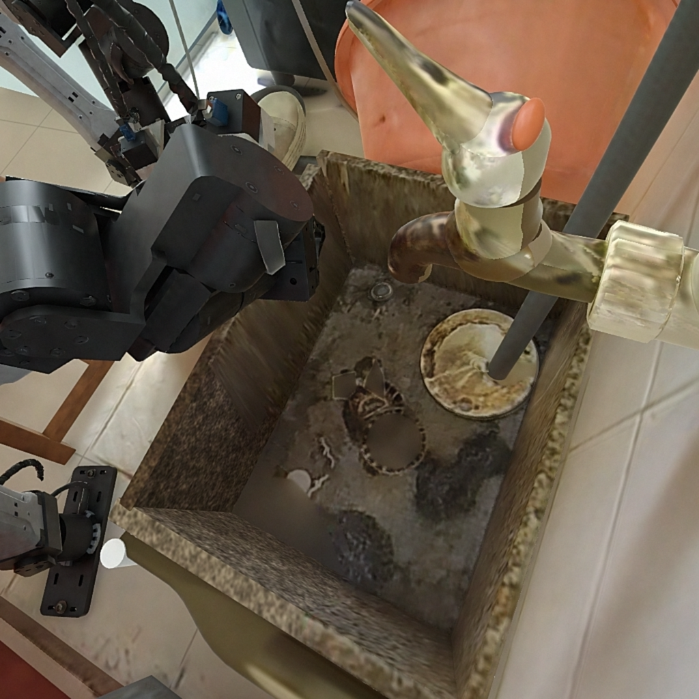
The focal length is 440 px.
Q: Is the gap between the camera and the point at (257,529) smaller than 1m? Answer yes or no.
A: Yes
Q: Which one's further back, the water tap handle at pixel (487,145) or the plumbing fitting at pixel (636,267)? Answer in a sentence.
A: Of the water tap handle at pixel (487,145) and the plumbing fitting at pixel (636,267), the one sitting further away is the plumbing fitting.
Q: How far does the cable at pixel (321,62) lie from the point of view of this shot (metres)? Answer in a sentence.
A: The distance from the camera to the cable at pixel (321,62) is 0.588m.
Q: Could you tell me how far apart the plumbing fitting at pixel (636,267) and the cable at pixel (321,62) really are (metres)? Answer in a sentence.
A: In the real scene, the plumbing fitting at pixel (636,267) and the cable at pixel (321,62) are separated by 0.600m, point to point.
